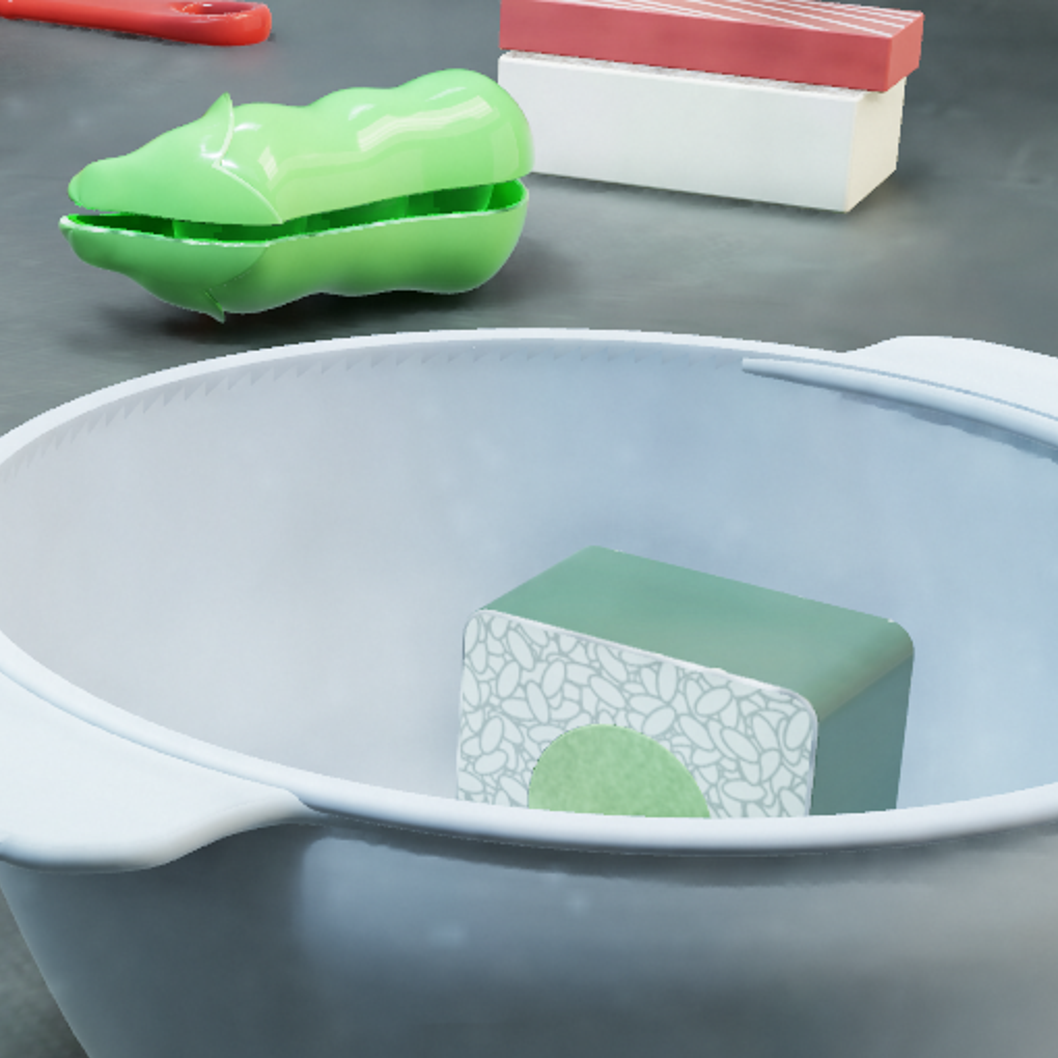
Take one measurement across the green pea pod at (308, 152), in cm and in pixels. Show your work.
True span: about 7.7 cm
Edge pixels: (75, 176), (530, 130)
Span in the image = sqrt((530 - 75)^2 + (176 - 130)^2) = 457 px
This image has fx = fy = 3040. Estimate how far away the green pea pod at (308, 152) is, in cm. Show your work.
Depth = focal length * true span / span in the image = 3040 * 7.7 / 457 = 51.2 cm
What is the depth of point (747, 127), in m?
0.56
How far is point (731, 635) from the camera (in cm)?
28.0
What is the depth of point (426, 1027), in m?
0.23
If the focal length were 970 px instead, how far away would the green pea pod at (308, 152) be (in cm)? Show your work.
Depth = focal length * true span / span in the image = 970 * 7.7 / 457 = 16.3 cm
